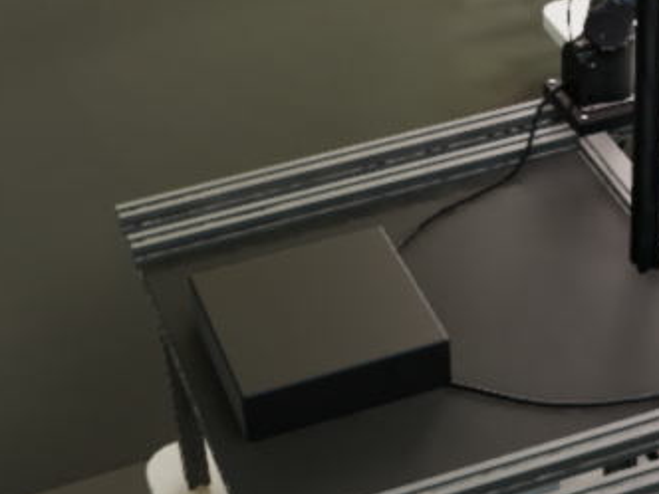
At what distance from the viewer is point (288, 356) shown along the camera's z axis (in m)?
2.016

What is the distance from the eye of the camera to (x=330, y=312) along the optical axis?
206.9 cm

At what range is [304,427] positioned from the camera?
2.022 m

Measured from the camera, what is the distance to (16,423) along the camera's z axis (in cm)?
323.6

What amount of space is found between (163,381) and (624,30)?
129.4 centimetres

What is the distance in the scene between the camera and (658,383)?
6.676ft

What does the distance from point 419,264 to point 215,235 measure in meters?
0.264

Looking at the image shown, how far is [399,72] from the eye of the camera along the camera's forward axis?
4.048 metres

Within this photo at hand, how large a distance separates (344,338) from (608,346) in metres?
0.309

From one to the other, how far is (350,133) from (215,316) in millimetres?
1827

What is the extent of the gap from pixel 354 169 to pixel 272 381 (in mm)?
492

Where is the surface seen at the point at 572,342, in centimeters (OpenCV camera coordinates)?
(28.0, 11.0, 210.2)

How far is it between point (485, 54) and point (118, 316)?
1.126 m

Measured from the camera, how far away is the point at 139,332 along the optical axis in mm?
3406

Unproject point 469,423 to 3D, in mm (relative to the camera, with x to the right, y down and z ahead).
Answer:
(153, 193, 2009)

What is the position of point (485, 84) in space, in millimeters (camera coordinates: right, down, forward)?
(341, -356, 3983)

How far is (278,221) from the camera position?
2.322m

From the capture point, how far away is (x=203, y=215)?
7.738ft
